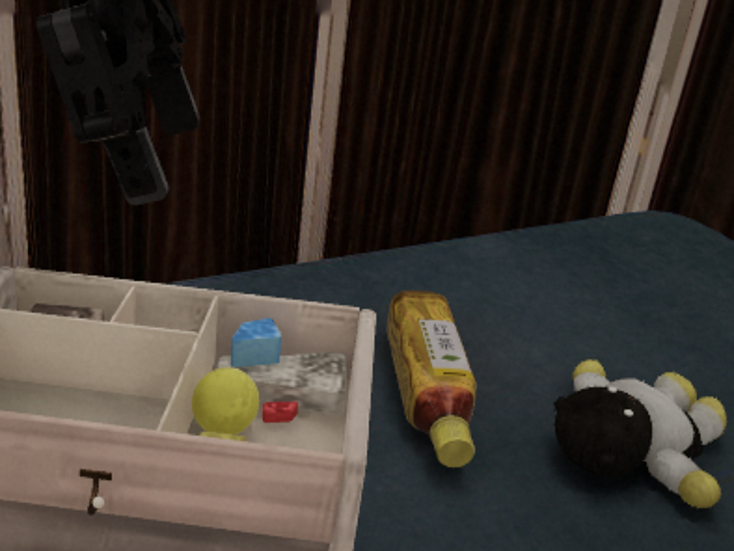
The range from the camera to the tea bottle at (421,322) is 0.85 m.
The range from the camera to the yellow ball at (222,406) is 0.43 m.
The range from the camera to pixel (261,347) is 0.47 m.
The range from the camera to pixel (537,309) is 1.02 m.
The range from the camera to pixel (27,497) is 0.39 m.
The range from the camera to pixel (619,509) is 0.75 m.
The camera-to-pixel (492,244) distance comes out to 1.15 m.
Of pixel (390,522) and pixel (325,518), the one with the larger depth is pixel (390,522).
